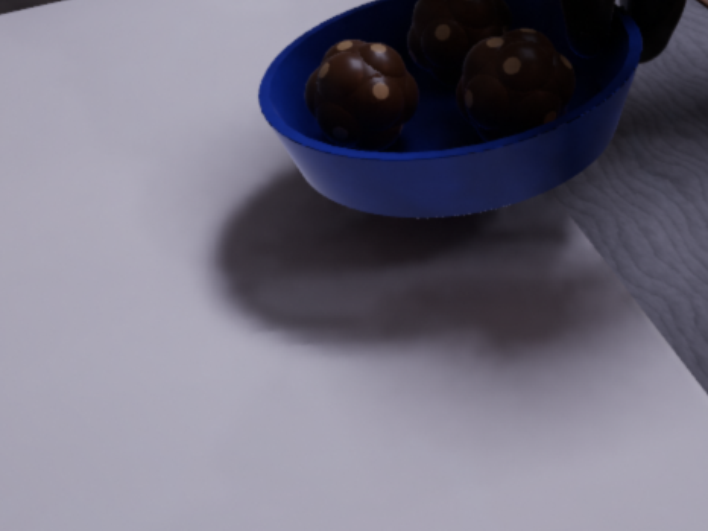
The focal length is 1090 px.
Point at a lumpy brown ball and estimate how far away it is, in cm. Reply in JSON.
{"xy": [345, 82], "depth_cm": 28.8}
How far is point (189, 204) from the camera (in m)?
0.35
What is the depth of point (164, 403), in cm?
27.4
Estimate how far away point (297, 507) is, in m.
0.24
